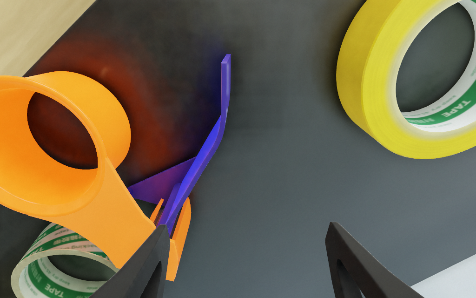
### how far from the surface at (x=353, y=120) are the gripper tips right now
~12.4cm

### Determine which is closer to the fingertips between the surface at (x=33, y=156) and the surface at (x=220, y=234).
the surface at (x=220, y=234)

